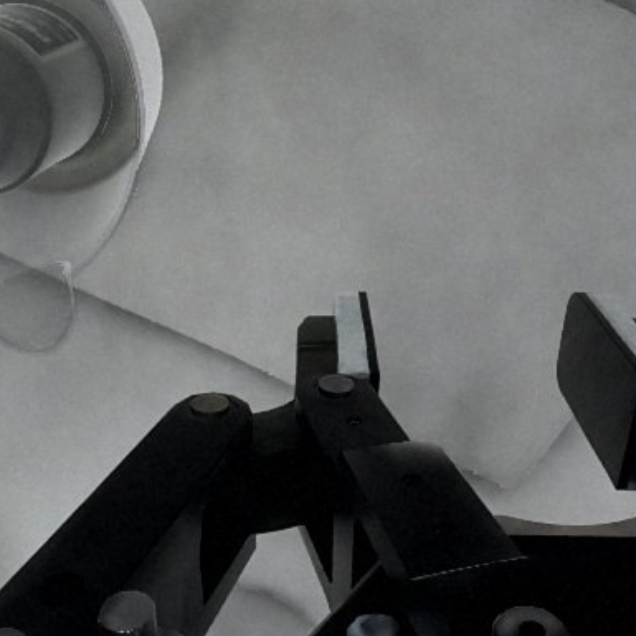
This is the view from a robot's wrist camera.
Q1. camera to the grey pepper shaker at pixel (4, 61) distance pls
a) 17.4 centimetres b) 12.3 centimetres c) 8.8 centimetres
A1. a

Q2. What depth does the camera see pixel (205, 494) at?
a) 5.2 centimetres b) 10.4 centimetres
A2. b

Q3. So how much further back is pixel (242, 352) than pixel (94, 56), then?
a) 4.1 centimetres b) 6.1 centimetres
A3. a

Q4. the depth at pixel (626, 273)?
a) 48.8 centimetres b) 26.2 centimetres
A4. b

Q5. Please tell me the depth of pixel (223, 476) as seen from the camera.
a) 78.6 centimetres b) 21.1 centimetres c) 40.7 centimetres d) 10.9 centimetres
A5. d

